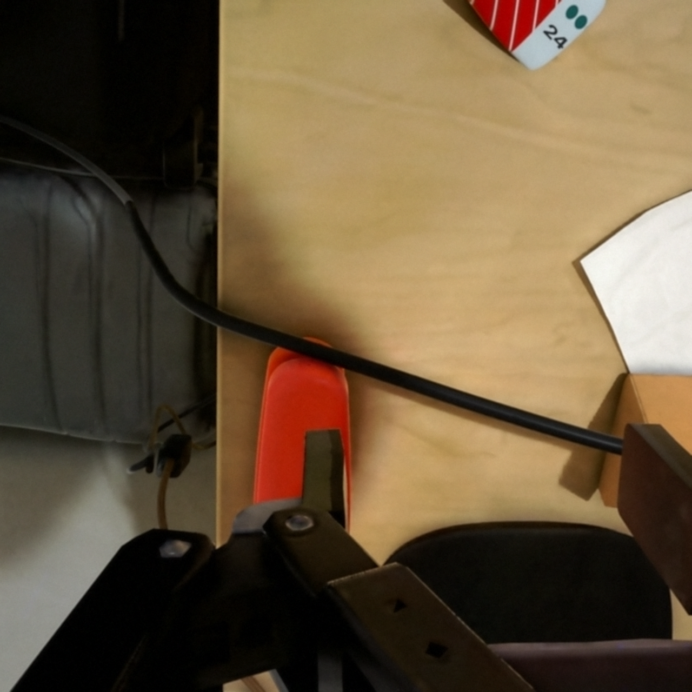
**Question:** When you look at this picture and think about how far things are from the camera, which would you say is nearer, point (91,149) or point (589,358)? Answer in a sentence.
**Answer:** Depth-wise, of point (91,149) and point (589,358), the nearer is point (589,358).

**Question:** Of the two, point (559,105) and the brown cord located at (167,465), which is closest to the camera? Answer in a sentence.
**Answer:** Point (559,105) and the brown cord located at (167,465) differ in depth, and the closer of them is point (559,105).

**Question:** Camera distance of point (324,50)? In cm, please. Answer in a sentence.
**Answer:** The distance from the camera to point (324,50) comes out to 28.1 centimeters.

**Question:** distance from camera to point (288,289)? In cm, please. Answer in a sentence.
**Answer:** From where the picture was taken, point (288,289) is about 32.2 centimeters away.

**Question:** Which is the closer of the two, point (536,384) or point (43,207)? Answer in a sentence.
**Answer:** Between point (536,384) and point (43,207), the one that comes first in depth is point (536,384).

